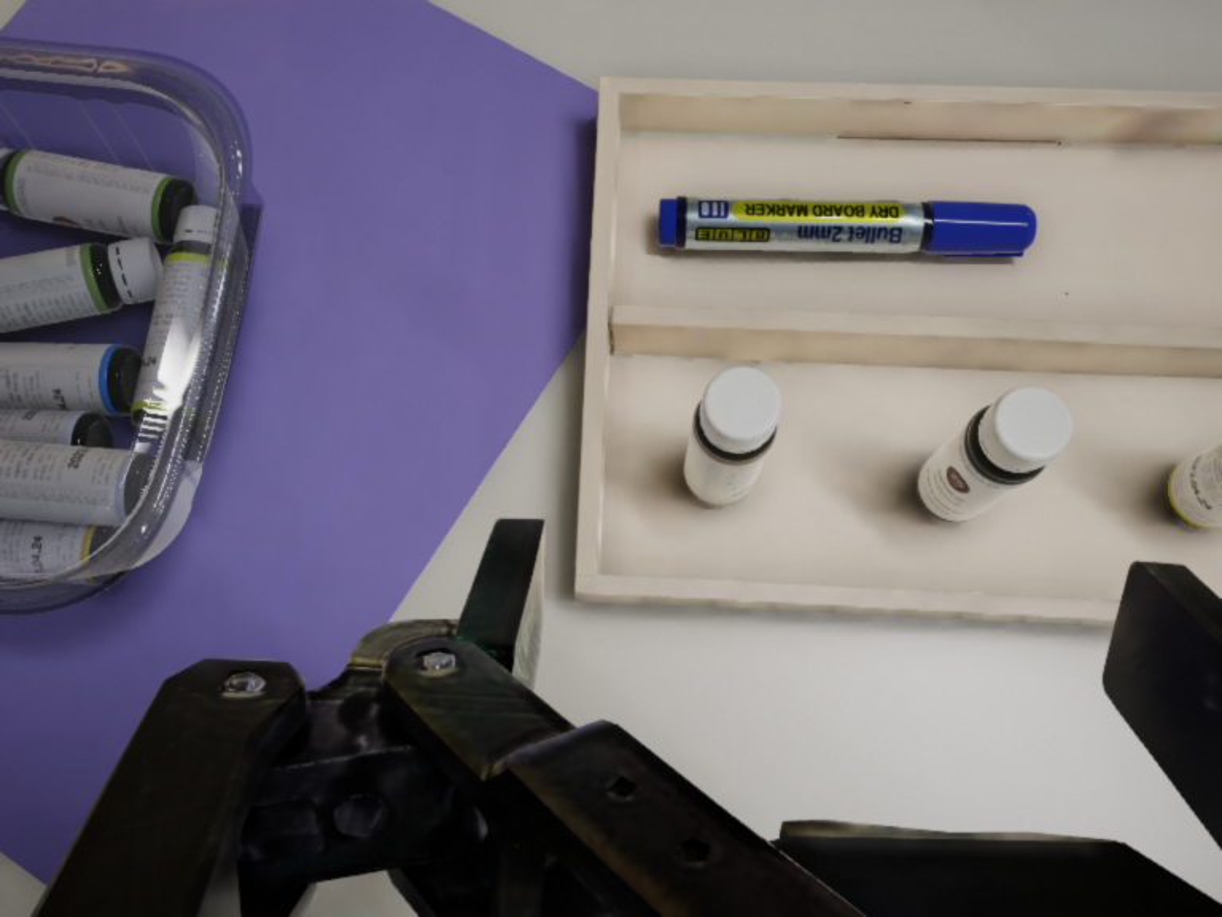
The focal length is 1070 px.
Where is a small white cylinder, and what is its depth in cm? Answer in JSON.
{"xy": [942, 487], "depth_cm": 33.4}
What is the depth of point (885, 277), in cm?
38.3
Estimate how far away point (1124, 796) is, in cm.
33.8
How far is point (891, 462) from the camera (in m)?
0.365
